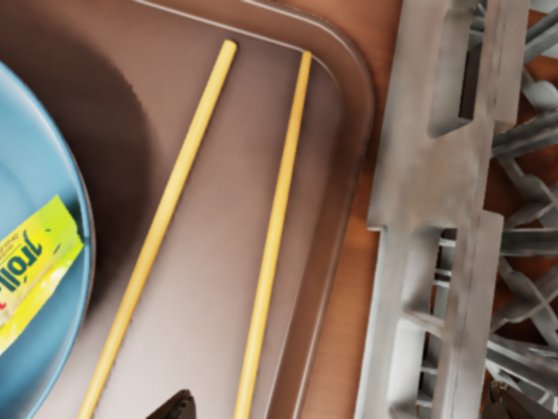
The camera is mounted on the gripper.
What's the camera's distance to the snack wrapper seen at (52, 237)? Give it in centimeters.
16.5 cm
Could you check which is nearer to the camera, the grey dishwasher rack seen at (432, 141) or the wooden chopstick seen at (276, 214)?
The grey dishwasher rack
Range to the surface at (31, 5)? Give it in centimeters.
21.2 cm
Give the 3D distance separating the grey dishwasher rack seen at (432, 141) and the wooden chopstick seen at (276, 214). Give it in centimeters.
8.5 cm
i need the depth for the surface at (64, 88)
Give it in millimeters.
210 mm
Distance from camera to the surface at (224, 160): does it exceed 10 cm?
Yes
